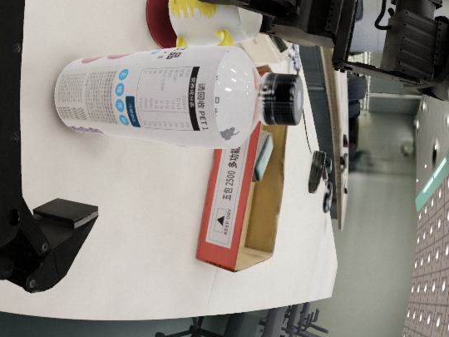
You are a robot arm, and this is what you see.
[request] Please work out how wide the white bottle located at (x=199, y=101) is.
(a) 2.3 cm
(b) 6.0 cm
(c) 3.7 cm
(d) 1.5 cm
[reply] b
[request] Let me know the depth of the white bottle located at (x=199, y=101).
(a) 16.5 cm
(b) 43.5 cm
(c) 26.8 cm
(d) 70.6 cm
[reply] a
